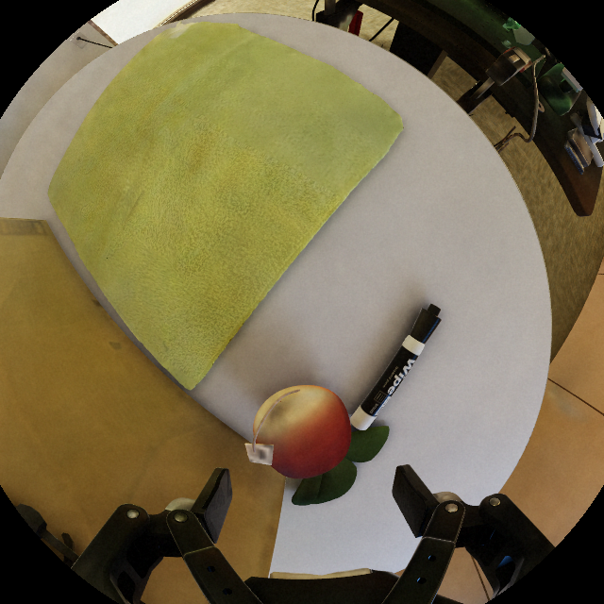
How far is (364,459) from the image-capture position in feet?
0.674

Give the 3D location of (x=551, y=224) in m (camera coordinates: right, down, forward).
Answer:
(1.346, -0.420, 0.763)

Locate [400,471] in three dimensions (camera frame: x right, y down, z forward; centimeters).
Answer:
(4.8, 8.3, 9.2)

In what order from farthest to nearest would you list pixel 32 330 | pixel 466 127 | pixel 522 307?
pixel 522 307 → pixel 466 127 → pixel 32 330

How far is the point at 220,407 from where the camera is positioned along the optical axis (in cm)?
21.2

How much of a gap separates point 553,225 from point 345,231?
150.0cm

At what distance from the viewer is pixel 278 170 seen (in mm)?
170

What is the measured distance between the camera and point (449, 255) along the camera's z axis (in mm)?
175

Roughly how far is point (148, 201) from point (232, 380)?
183mm

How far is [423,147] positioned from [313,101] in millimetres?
101

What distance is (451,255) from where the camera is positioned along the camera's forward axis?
0.175m

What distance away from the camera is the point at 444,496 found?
0.067 m

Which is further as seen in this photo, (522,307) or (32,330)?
(522,307)

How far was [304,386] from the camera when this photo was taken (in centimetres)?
17.3

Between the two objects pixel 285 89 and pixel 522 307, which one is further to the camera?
pixel 522 307

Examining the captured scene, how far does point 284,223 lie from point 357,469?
0.838 feet

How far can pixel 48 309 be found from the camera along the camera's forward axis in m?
0.138
